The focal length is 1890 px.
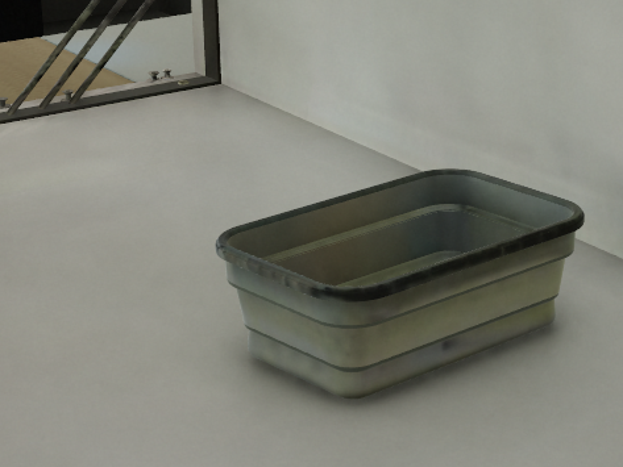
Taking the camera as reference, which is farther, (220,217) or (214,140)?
(214,140)

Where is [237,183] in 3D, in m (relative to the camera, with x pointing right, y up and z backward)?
(-0.046, 0.031, -1.188)

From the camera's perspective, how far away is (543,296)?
941 millimetres

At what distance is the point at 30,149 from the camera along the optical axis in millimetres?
1267

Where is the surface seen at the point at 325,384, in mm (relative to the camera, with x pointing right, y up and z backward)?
(7, -71, -884)

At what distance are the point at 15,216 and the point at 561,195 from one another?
32.6 cm

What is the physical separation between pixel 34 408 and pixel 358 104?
0.435 m

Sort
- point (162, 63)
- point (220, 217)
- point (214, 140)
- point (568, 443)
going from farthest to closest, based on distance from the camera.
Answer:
point (162, 63), point (214, 140), point (220, 217), point (568, 443)

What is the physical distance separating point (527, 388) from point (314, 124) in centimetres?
45.6

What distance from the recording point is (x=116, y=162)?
123.5 cm

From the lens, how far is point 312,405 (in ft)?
2.874

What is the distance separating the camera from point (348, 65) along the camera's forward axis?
125.3 centimetres

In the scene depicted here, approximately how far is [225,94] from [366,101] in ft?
0.572

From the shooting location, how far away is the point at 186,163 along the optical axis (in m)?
1.229

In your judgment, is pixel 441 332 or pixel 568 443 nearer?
pixel 568 443

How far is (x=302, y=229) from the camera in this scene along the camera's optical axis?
95.2 centimetres

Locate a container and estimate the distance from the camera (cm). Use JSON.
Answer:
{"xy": [428, 288], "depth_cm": 87.5}

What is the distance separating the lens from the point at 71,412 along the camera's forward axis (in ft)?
2.876
